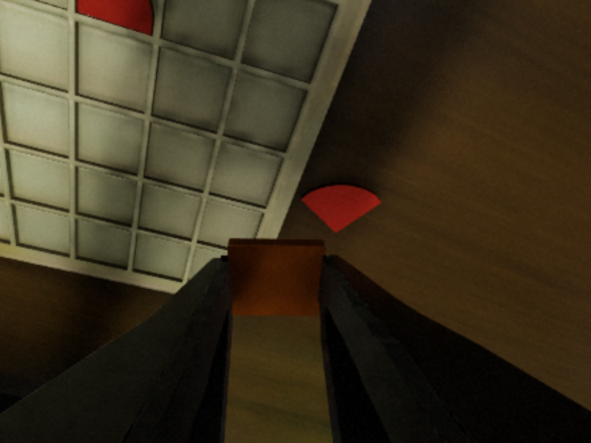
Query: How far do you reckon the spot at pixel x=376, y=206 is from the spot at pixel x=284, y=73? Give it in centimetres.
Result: 7.5
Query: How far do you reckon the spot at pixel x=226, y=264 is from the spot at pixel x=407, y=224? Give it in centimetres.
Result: 11.1
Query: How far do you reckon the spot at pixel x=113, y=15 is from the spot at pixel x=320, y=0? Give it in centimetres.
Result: 6.9
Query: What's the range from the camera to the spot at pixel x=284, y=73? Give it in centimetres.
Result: 12.3
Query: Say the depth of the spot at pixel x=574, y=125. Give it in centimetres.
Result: 14.5
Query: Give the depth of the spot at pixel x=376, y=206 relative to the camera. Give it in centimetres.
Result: 16.3
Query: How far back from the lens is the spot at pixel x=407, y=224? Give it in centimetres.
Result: 17.0
